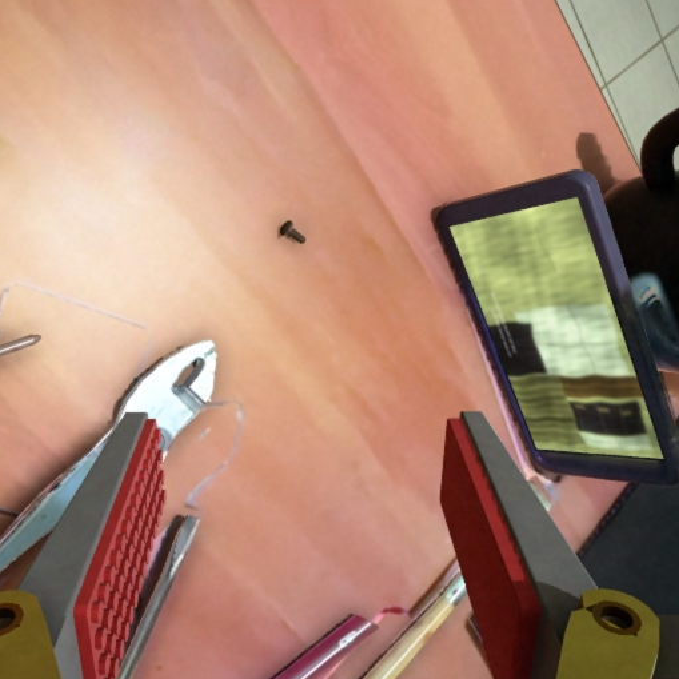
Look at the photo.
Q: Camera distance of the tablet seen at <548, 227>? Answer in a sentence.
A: The tablet seen at <548, 227> has a depth from the camera of 0.33 m.
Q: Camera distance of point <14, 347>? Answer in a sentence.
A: Point <14, 347> has a depth from the camera of 0.27 m.
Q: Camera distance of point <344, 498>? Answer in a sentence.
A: Point <344, 498> has a depth from the camera of 0.36 m.
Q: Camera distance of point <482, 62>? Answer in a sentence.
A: Point <482, 62> has a depth from the camera of 0.39 m.
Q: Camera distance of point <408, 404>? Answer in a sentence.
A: Point <408, 404> has a depth from the camera of 0.37 m.
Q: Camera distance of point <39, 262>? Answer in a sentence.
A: Point <39, 262> has a depth from the camera of 0.28 m.
